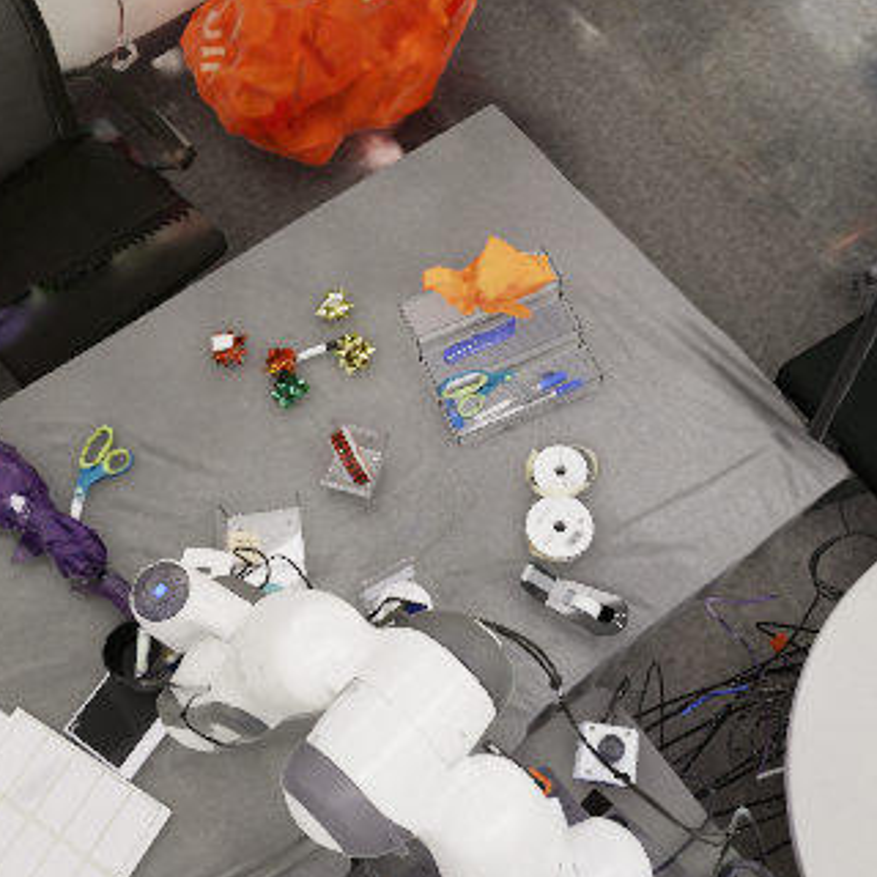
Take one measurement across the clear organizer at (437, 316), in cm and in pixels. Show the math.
Actual size: about 26.5 cm
Opposite edges: (425, 377), (575, 312)
Apparent size = sqrt((575 - 425)^2 + (377 - 312)^2) = 163 px
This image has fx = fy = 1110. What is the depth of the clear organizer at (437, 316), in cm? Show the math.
Depth = focal length * actual size / apparent size = 1110 * 26.5 / 163 = 180.5 cm
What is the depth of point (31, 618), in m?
1.67
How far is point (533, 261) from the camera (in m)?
1.76
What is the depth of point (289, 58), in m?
2.65
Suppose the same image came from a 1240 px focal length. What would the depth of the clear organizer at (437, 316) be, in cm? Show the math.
Depth = focal length * actual size / apparent size = 1240 * 26.5 / 163 = 201.6 cm
